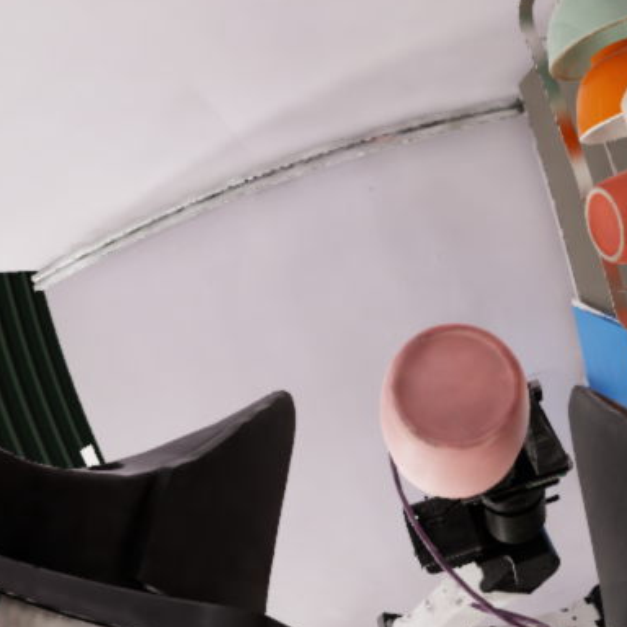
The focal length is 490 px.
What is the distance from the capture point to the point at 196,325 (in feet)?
2.802

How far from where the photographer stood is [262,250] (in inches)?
32.70

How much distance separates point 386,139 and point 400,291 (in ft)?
0.838

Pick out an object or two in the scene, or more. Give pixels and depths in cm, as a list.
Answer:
- pink cup (474, 433): 16.7 cm

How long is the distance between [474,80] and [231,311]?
536 mm

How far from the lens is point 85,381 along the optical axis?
891 millimetres

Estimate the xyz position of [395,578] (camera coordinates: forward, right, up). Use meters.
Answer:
(0.852, 0.143, -0.520)

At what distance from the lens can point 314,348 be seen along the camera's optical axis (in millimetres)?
833

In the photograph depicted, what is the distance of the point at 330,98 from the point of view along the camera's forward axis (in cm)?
59.5

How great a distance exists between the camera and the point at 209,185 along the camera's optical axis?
819 millimetres

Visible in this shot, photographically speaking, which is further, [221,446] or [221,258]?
[221,258]

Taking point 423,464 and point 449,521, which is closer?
point 423,464

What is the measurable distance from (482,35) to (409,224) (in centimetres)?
36.6

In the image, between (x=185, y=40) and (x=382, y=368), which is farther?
(x=382, y=368)

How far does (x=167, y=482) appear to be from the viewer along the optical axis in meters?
0.080

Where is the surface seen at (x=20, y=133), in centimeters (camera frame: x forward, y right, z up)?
(39.2, -28.5, 17.2)

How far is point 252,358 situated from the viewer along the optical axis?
0.847 metres

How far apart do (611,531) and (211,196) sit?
0.808m
